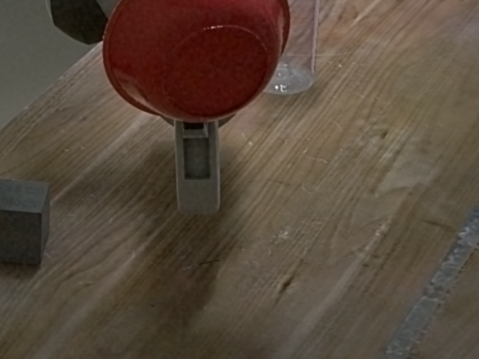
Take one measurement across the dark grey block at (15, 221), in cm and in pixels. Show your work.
Actual span ≈ 7.4 cm
Edges: (12, 261), (19, 180)
Span in pixels = sqrt((19 - 12)^2 + (261 - 180)^2) = 81 px
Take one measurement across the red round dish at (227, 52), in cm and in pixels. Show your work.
Actual span ≈ 14.3 cm
Edges: (115, 8), (278, 63)
Span in pixels = sqrt((278 - 115)^2 + (63 - 8)^2) = 172 px
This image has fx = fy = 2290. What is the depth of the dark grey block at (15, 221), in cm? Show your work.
Depth = focal length * actual span / span in pixels = 2290 * 7.4 / 81 = 209.2 cm
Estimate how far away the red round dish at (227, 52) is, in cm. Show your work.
Depth = focal length * actual span / span in pixels = 2290 * 14.3 / 172 = 190.4 cm
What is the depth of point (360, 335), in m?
1.946
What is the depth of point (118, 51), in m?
1.891
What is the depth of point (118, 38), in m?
1.887
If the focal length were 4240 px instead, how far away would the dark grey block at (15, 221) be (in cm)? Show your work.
Depth = focal length * actual span / span in pixels = 4240 * 7.4 / 81 = 387.4 cm
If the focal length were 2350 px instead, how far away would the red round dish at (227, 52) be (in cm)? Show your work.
Depth = focal length * actual span / span in pixels = 2350 * 14.3 / 172 = 195.4 cm
